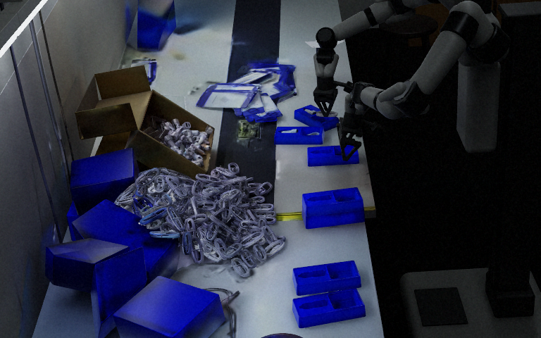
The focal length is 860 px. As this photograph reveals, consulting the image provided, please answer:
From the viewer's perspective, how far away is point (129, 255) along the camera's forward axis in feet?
7.06

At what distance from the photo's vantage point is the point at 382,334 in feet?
6.61

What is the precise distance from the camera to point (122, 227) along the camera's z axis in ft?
7.54

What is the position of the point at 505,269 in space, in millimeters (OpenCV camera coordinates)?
(759, 324, 2794)

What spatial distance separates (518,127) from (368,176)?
0.47 metres

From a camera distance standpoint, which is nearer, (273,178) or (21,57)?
(21,57)

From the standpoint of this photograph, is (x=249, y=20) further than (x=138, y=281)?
Yes

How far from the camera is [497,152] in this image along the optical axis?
2652 millimetres

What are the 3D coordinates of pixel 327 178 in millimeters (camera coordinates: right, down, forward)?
(177, 30, 2702)

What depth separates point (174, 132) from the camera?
9.107ft

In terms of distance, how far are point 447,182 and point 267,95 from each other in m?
1.22

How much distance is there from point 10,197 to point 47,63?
1.919ft

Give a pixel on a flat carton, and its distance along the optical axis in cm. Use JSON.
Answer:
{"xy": [225, 97], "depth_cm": 324.3}

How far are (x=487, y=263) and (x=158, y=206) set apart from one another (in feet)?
5.43

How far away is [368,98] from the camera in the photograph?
2430mm

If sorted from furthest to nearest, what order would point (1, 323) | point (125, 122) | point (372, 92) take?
point (125, 122), point (372, 92), point (1, 323)

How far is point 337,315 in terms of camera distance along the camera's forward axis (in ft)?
6.77

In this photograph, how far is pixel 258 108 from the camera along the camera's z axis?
124.11 inches
